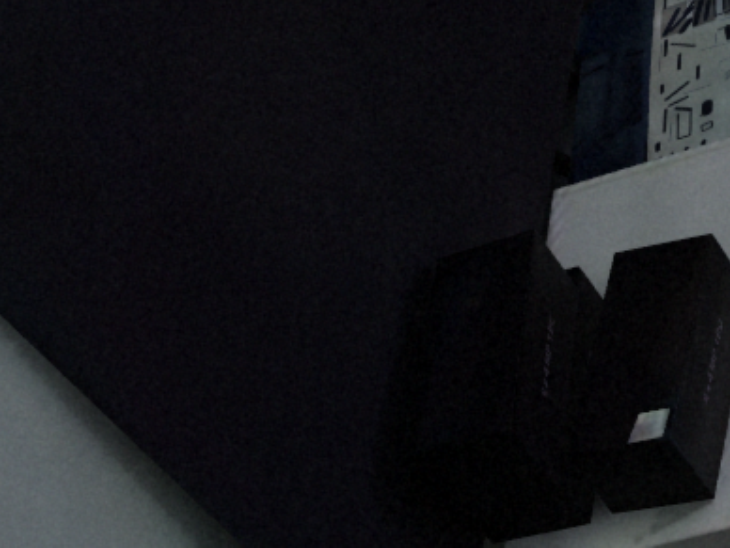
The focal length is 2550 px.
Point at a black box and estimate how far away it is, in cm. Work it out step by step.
Position in the image: (693, 353)
Endpoints: (634, 510), (684, 239)
Span in the image = sqrt((684 - 634)^2 + (510 - 239)^2) = 276 px
Real span: about 21.9 cm
Depth = focal length * real span / span in the image = 2550 * 21.9 / 276 = 202.3 cm
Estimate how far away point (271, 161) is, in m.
1.901
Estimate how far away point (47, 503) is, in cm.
159.6
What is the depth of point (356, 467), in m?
1.871
